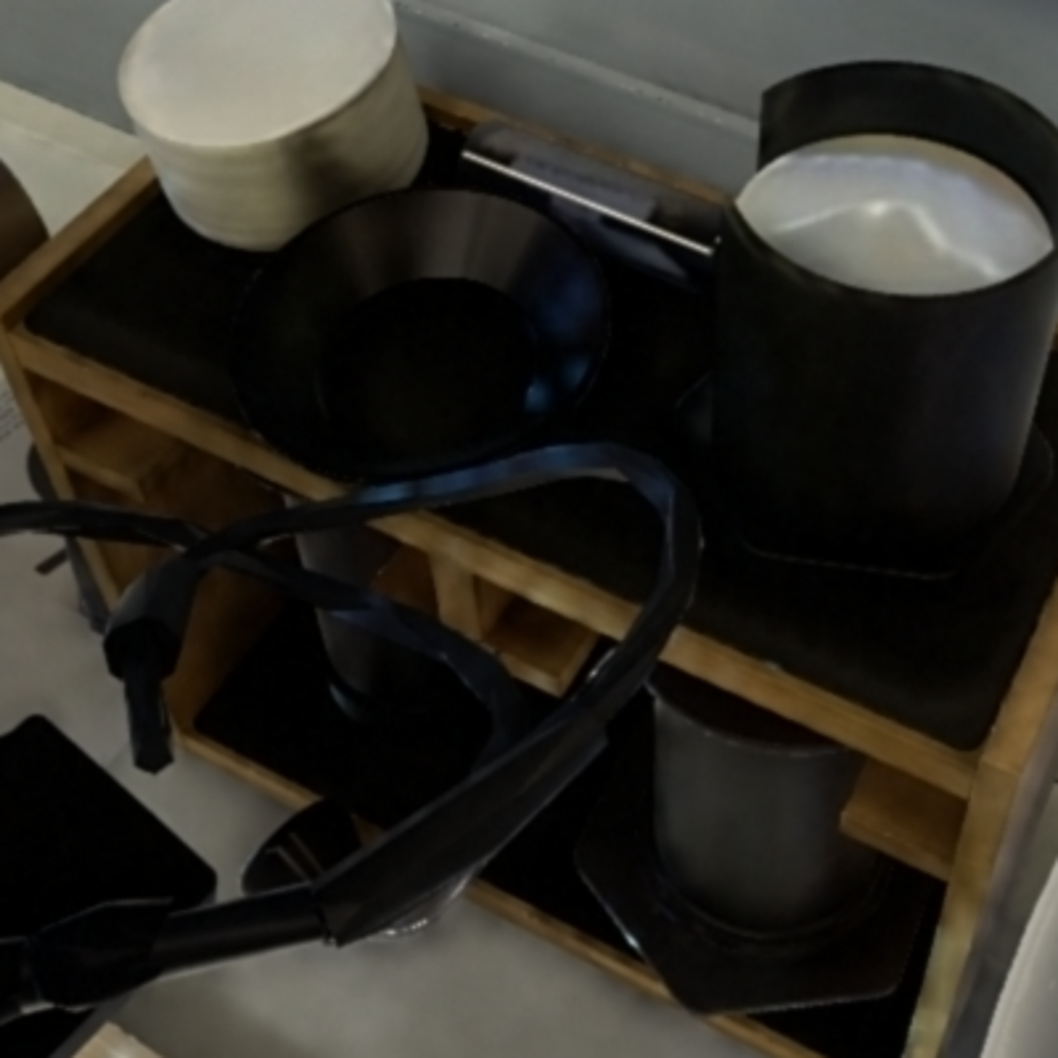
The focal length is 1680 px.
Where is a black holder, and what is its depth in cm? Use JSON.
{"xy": [808, 448], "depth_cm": 31.8}
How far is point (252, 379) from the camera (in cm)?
35.0
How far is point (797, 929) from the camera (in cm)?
44.4
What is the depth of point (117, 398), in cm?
38.1
